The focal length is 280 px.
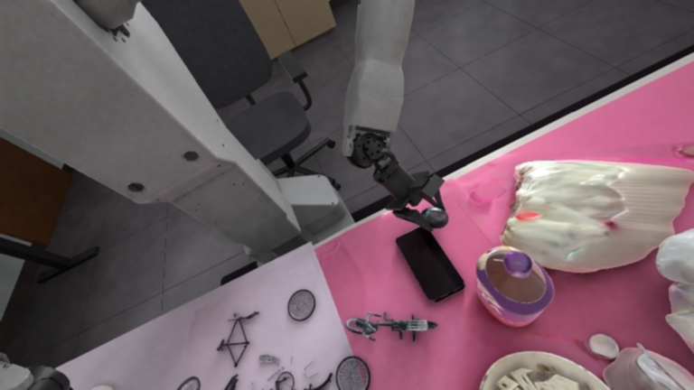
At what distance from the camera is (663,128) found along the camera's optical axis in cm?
61.2

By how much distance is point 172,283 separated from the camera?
68.31 inches

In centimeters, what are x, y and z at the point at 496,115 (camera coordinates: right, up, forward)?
(90.0, 48.1, 167.4)

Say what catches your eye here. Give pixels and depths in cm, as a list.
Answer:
- small white lid (604, 349): 44.9 cm
- black phone (421, 241): 62.2 cm
- white bowl (512, 362): 45.5 cm
- tea bottle (508, 301): 40.6 cm
- shiny dark rounded disc (437, 222): 58.9 cm

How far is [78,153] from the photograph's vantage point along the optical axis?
44.3cm

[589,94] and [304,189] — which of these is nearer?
[304,189]

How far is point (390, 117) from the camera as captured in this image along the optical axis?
1.724 feet

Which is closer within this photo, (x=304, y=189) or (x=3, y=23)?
(x=3, y=23)

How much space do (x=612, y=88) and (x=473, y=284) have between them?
172.9 cm

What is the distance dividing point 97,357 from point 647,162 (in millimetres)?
1396

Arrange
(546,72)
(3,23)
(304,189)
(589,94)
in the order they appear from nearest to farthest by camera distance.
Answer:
(3,23), (304,189), (589,94), (546,72)

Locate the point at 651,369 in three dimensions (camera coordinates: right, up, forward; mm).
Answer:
(389, -223, 355)

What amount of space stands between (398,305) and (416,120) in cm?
149.6

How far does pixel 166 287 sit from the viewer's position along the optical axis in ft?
5.67

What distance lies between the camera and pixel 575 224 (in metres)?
0.47

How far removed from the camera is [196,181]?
2.022ft

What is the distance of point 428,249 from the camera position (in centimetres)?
60.8

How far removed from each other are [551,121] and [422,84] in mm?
849
